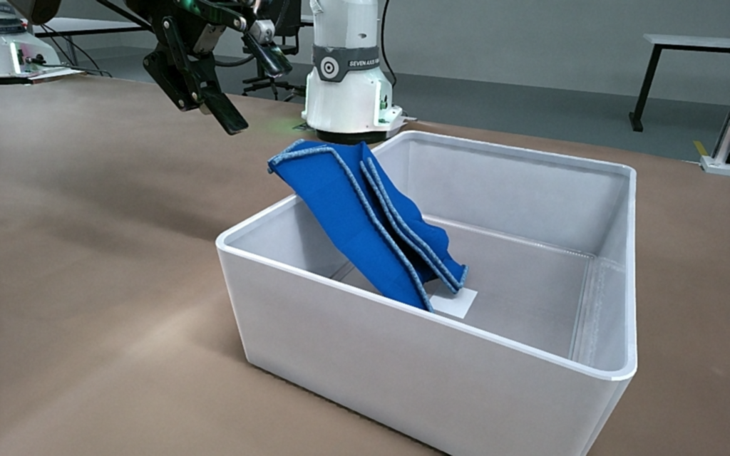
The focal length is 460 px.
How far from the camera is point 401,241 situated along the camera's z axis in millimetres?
407

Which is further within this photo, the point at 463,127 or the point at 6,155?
the point at 463,127

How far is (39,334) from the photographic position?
359 millimetres

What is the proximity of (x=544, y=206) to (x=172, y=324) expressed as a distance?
387 mm

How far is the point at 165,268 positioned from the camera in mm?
449

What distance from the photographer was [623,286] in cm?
29.1

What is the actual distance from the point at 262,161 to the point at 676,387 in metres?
0.606

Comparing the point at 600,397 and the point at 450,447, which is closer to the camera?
the point at 600,397

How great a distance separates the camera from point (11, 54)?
119.9 cm

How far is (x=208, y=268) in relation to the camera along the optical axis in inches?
17.76

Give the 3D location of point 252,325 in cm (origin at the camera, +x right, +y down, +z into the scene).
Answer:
(-7.6, 6.6, 30.7)

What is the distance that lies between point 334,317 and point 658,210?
540 millimetres

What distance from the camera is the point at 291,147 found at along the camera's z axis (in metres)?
0.385

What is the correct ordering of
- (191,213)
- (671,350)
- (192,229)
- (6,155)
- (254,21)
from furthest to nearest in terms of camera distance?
1. (6,155)
2. (191,213)
3. (192,229)
4. (671,350)
5. (254,21)

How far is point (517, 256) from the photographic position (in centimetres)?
48.3

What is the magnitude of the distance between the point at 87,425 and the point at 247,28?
0.291 meters

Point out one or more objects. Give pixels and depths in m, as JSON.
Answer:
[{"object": "blue cloth", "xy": [403, 264], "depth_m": 0.381}]

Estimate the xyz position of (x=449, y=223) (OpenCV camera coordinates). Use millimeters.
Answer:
(102, -6, 548)
